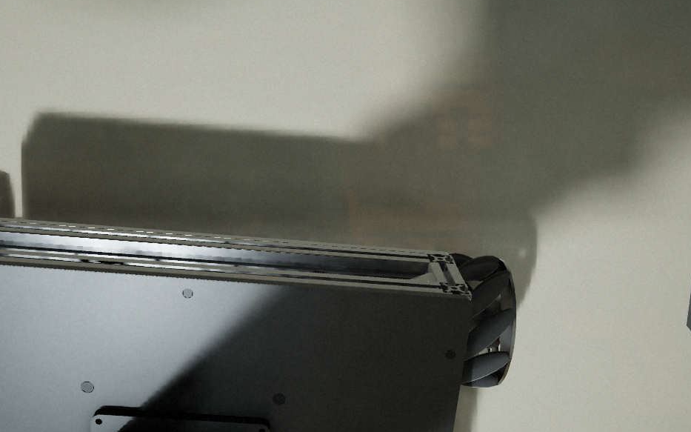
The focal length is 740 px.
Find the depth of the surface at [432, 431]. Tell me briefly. Relative to the camera, the surface at [432, 431] sits at a depth of 75.3 centimeters.
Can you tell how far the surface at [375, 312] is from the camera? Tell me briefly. From where the picture was taken, the surface at [375, 312] is about 71.1 centimeters away.
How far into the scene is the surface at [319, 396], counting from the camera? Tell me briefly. From the viewpoint of this photo, the surface at [319, 396] is 73.5 centimeters away.
